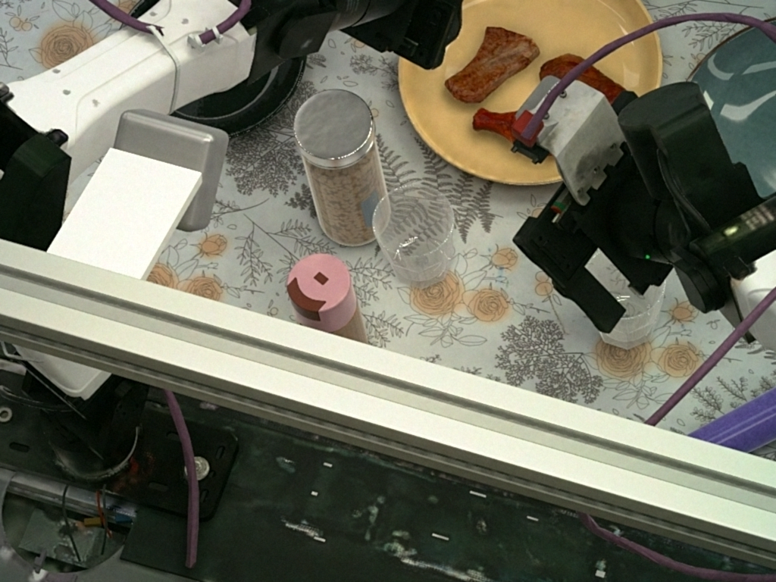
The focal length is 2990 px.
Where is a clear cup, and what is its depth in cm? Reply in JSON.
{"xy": [422, 215], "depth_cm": 222.6}
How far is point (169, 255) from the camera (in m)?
2.267
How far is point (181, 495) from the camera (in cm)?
217.4
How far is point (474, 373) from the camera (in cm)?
220.2
